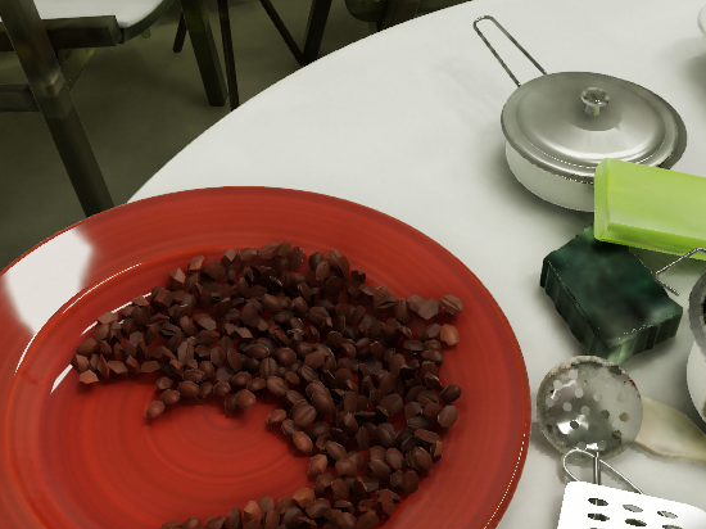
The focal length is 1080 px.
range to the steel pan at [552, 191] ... 57.4 cm
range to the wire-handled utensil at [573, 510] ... 43.7 cm
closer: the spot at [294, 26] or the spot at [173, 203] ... the spot at [173, 203]
